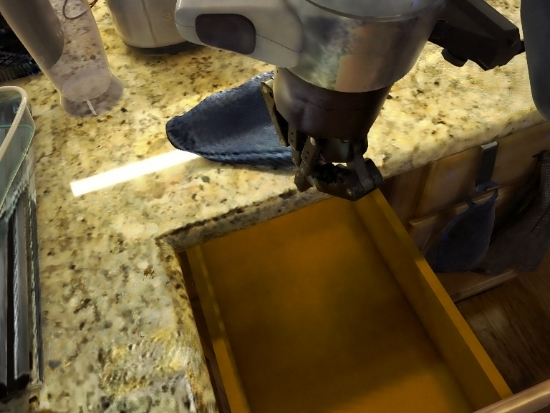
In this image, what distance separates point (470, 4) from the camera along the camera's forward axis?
0.244m

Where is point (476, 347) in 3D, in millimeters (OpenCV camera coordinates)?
(215, 150, 452)

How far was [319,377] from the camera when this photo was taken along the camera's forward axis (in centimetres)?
52.7

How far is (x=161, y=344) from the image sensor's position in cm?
39.5

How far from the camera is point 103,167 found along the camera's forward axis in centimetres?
52.6

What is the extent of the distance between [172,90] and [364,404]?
482 millimetres

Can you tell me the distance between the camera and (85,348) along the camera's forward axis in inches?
15.70

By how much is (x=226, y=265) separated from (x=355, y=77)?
457 mm

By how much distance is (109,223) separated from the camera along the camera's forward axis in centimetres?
47.8

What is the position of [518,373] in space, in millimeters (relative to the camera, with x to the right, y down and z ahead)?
(686, 470, 1196)

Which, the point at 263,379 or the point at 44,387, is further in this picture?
the point at 263,379

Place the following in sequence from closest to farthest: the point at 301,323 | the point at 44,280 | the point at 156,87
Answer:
1. the point at 44,280
2. the point at 301,323
3. the point at 156,87

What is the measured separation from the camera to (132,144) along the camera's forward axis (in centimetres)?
54.5

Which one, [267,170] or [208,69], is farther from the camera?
[208,69]

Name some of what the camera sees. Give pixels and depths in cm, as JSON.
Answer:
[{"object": "blue cloth", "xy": [468, 249], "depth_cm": 73.4}, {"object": "black hook", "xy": [485, 162], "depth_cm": 58.2}, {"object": "clear plastic container", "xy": [74, 28], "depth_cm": 49.1}]

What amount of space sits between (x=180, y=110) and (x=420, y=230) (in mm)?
433

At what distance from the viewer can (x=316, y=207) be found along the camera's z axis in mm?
671

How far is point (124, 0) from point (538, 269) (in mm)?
1404
